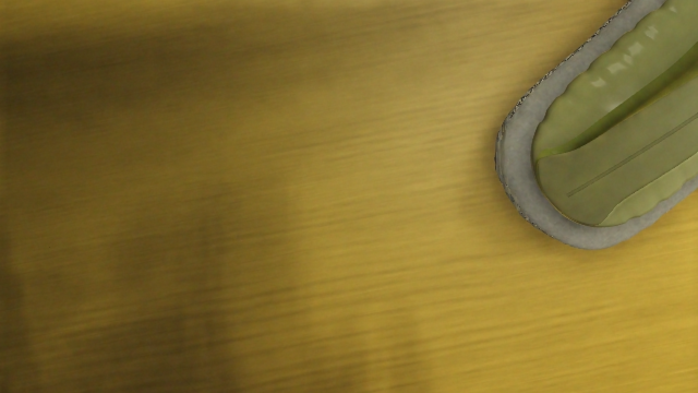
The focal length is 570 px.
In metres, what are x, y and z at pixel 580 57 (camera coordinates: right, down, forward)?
(0.099, -0.060, 0.246)

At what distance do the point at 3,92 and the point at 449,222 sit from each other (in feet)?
0.705

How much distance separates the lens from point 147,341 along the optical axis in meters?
0.272

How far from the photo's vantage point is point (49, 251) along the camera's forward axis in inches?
10.59

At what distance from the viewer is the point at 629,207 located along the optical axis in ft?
0.799

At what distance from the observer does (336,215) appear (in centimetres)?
26.9

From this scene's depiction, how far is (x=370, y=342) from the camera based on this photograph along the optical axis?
272 millimetres

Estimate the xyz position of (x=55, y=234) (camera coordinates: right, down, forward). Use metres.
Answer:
(-0.137, 0.018, 0.269)

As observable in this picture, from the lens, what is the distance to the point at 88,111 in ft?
0.870

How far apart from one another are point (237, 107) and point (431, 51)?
93 mm

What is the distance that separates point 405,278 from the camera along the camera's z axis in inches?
10.65

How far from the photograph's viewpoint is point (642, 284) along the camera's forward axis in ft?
0.889

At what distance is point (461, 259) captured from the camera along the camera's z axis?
0.886 feet

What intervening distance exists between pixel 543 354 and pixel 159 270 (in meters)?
0.186

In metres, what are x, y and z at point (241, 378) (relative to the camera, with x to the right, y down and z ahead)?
(-0.051, 0.086, 0.273)

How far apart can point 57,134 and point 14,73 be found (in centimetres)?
3.4

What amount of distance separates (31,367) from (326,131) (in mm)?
179

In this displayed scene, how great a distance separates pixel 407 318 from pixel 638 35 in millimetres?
159

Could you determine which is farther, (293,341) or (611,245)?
(293,341)
